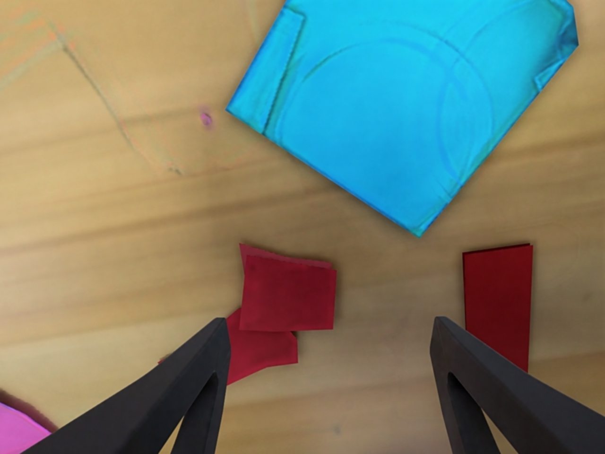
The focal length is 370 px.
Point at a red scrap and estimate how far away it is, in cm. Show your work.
Location: (267, 303)
Edges: (243, 292), (334, 301)
Span in pixels = √((334 − 243)² + (301 − 292)²) = 91 px
True span ≈ 4.0 cm
Distance from the camera = focal length × true span / span in pixels = 370 × 4.0 / 91 = 16.3 cm
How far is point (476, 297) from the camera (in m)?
0.162
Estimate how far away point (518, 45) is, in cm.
12.8
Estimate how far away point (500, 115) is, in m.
0.136
